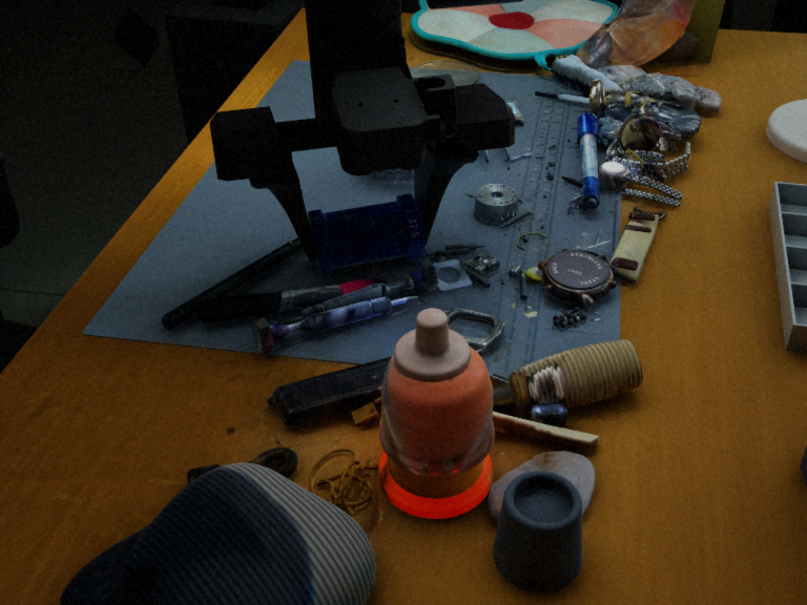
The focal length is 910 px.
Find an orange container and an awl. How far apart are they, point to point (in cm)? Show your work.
Orange container: pixel (431, 397), depth ~ 40.5 cm
Awl: pixel (539, 379), depth ~ 48.9 cm
Difference in the image plane ~ 6.1 cm
Depth difference = 48.9 - 40.5 = 8.4 cm
Straight-line distance = sqrt(difference in the image plane**2 + depth difference**2) = sqrt(6.1**2 + 8.4**2) = 10.4 cm
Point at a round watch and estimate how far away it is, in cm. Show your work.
Pixel: (577, 276)
Edge pixels: (541, 271), (616, 284)
Span in pixels = sqrt((616 - 541)**2 + (284 - 271)**2) = 76 px
Physical span ~ 4.8 cm
Distance from the camera = focal length * physical span / span in pixels = 910 * 4.8 / 76 = 57.5 cm
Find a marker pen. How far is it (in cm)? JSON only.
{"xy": [590, 163], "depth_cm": 68.7}
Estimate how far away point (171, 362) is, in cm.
54.3
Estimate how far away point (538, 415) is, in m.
0.483
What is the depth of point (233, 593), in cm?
36.7
